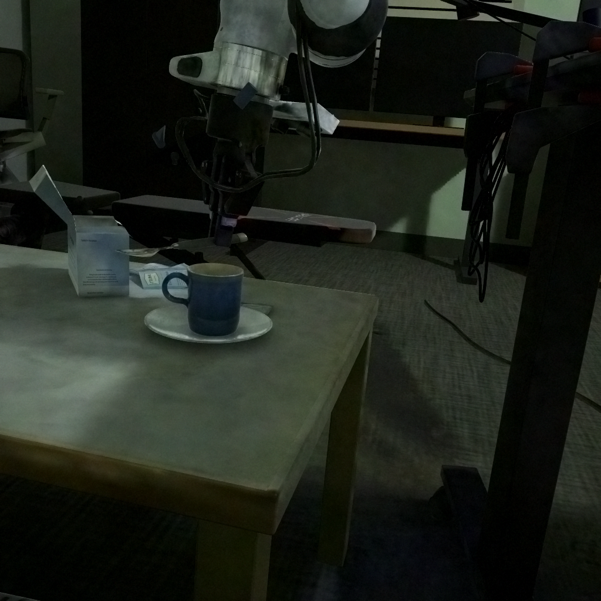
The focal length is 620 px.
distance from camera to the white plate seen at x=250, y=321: 0.72 m
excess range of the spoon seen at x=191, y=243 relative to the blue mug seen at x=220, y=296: 0.10 m
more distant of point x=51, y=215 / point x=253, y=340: Point x=51, y=215
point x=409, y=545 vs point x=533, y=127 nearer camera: Point x=533, y=127
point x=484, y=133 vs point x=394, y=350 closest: Point x=484, y=133
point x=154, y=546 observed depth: 1.01 m
